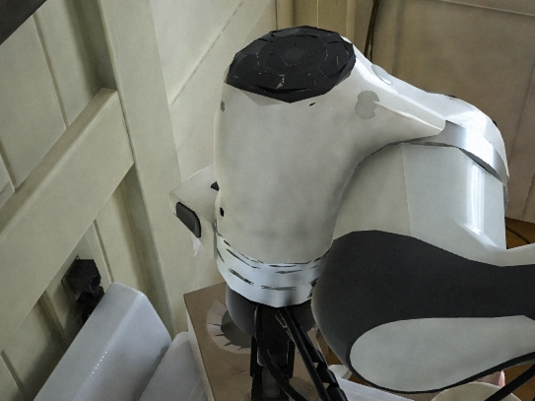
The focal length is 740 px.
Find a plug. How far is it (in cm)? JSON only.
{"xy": [83, 279], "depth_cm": 72.0}
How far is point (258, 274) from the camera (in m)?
0.471
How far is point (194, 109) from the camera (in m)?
1.286
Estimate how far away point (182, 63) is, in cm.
121.7
